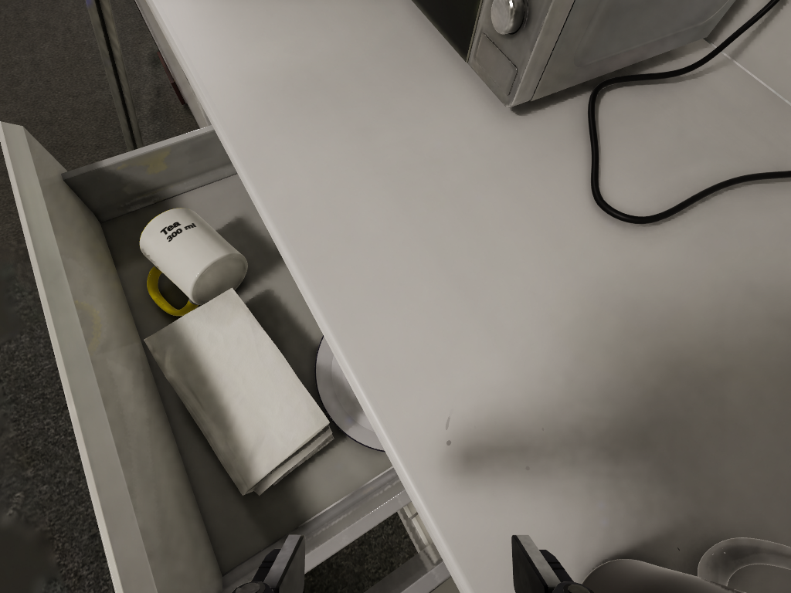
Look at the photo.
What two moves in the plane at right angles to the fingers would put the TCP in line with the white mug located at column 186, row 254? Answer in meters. Left 0.244 meters; up 0.187 meters
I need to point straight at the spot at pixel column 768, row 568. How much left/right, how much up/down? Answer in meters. Right 0.233 meters; down 0.056 meters
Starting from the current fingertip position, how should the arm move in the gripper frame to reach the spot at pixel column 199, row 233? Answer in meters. Left 0.238 meters; up 0.215 meters; forward 0.265 meters
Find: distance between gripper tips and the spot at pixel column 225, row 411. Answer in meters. 0.308 meters
